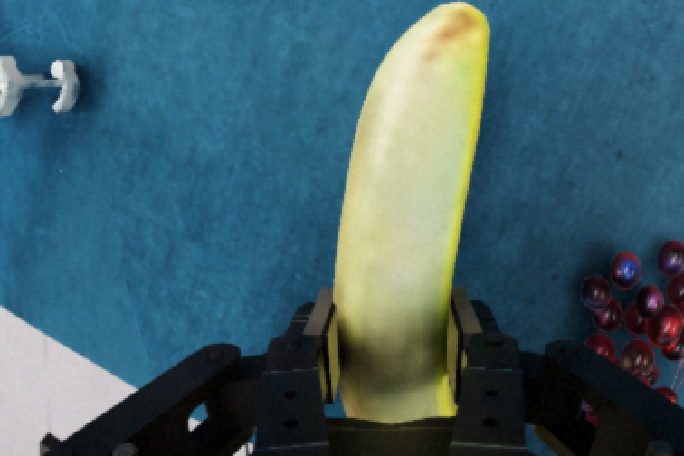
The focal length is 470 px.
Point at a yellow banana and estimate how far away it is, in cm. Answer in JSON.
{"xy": [427, 134], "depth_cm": 11.7}
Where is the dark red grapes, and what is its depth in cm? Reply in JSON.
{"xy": [668, 323], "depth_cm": 20.5}
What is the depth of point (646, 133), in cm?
20.9
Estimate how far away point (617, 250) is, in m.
0.23
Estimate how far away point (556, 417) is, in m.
0.11
